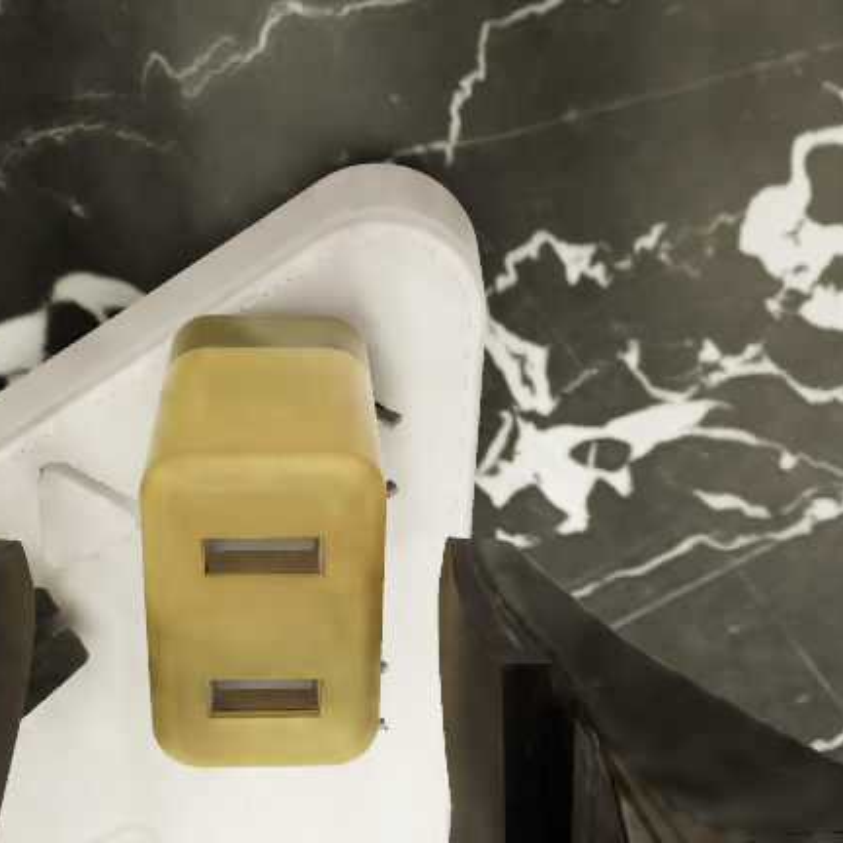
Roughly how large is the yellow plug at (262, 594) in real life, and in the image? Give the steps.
Physical size ≈ 5.7 cm
Edge pixels: (262, 314), (262, 766)
Size in the image = 766 − 314 = 452 px
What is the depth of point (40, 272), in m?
0.22
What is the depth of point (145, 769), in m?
0.21
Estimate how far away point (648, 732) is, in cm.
8.8
